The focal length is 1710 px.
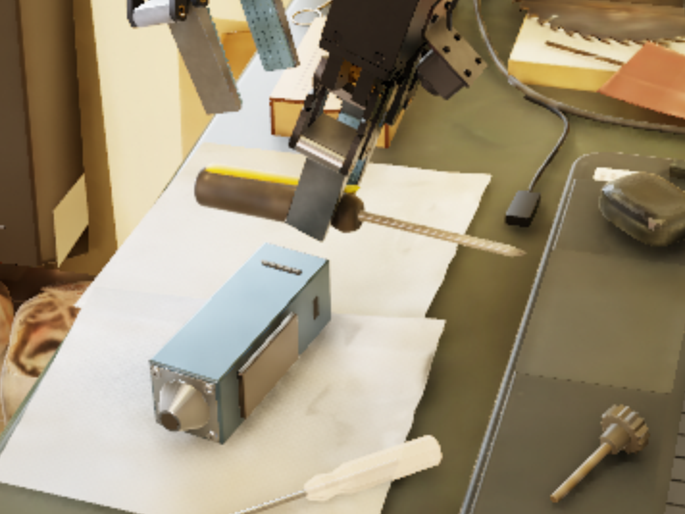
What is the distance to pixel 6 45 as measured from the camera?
2.06 m

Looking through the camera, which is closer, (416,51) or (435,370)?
(416,51)

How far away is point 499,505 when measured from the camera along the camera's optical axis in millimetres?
807

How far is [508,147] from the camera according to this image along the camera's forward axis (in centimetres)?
116.8

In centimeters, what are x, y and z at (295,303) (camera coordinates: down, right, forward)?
(2.5, -2.6, 93.2)

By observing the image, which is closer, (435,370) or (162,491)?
(162,491)

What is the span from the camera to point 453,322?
994 mm

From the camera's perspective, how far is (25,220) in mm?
2189

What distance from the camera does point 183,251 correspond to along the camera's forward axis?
1.06 metres

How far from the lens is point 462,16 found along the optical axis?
1346 millimetres

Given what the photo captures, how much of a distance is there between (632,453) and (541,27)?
1.708 feet

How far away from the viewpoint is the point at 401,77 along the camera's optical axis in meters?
0.87

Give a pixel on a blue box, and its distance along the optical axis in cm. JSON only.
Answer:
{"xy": [210, 370], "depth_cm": 87.9}

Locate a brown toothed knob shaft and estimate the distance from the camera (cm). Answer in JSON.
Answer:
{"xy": [628, 439], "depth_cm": 82.6}

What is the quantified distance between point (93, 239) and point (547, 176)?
1.35m

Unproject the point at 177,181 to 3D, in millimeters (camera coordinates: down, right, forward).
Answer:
(-49, -108, 1129)

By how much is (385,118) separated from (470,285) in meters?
0.15

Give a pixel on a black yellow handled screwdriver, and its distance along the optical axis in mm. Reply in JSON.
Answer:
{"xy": [216, 187], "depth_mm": 962}

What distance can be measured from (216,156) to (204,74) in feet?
0.63

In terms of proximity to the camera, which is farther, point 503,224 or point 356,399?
point 503,224
